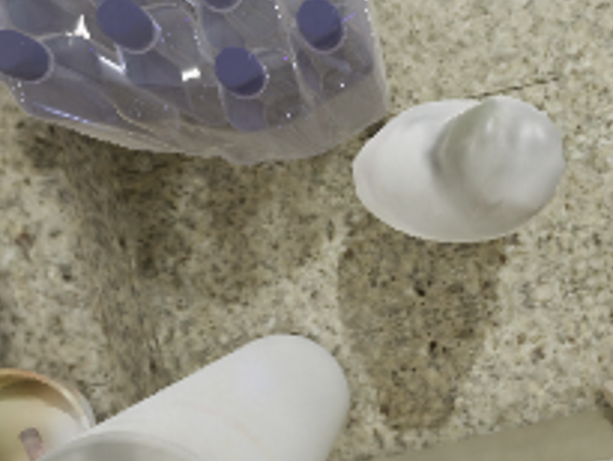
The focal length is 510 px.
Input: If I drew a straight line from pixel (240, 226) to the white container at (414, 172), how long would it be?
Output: About 0.259 m.
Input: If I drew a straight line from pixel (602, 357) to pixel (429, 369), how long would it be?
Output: About 0.184 m.
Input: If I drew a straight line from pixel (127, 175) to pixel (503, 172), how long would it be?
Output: About 0.421 m.
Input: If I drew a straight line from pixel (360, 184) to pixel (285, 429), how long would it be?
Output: About 0.200 m.
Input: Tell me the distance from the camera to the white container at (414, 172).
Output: About 0.350 m.
